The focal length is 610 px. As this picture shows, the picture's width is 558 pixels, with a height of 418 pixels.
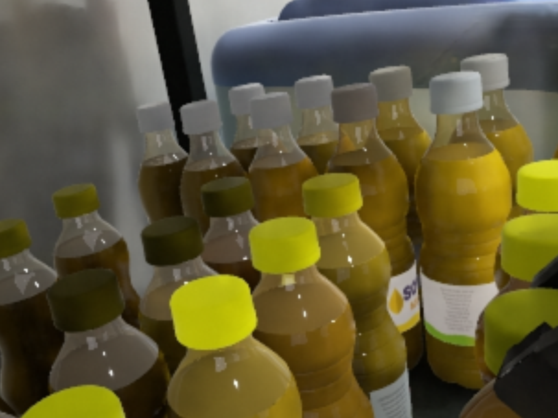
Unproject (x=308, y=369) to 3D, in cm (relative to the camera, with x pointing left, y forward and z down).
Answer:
(-1.3, 27.8, 7.2)

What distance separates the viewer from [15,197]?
503mm

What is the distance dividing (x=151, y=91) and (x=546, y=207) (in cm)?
48.5

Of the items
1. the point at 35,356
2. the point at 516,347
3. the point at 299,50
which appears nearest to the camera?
the point at 516,347

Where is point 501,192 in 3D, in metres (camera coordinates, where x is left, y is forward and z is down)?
(-0.143, 0.415, -0.011)

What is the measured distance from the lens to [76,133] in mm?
570

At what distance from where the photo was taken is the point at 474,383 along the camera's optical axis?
456 mm

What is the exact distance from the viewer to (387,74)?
0.48 metres

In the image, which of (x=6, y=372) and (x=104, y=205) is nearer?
(x=6, y=372)

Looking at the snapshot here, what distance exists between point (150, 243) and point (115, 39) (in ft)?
1.28

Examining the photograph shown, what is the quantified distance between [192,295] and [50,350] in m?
0.19

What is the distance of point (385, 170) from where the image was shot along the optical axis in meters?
0.44

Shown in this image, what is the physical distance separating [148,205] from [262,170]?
0.14 meters

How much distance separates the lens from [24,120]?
0.51 metres

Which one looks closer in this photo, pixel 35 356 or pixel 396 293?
pixel 35 356

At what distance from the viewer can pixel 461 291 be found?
43.3 centimetres

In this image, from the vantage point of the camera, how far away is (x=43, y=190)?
0.53 meters

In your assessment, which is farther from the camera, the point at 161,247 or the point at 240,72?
the point at 240,72

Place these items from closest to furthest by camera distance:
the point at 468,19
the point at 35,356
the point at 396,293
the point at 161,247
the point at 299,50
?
the point at 161,247 < the point at 35,356 < the point at 396,293 < the point at 468,19 < the point at 299,50

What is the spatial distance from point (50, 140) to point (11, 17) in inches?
4.32

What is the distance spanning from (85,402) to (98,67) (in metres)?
0.49

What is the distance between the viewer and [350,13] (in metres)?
0.61

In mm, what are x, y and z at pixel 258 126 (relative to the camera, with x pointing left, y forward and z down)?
(16, 468, -63)
